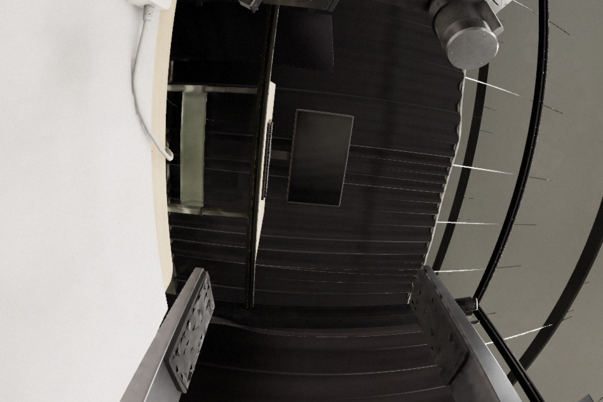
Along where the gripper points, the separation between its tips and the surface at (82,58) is 10.2 cm.
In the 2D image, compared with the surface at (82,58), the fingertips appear lower.
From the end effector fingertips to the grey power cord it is 28.8 cm.
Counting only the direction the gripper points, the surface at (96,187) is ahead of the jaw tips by 11.7 cm.
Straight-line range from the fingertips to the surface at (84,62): 24.9 cm.
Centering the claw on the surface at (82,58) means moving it 18.9 cm left and 12.7 cm up.
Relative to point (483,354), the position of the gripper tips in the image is higher.
